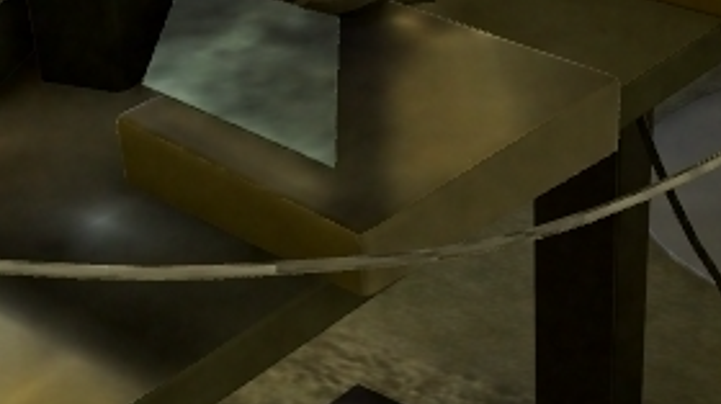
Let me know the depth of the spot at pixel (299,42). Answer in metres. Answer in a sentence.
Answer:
As far as I can tell, the spot at pixel (299,42) is 0.554 m from the camera.
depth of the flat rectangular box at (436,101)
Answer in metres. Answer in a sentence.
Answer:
As far as I can tell, the flat rectangular box at (436,101) is 0.514 m from the camera.
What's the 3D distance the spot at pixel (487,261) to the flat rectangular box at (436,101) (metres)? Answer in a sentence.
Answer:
The distance from the spot at pixel (487,261) to the flat rectangular box at (436,101) is 1.369 m.
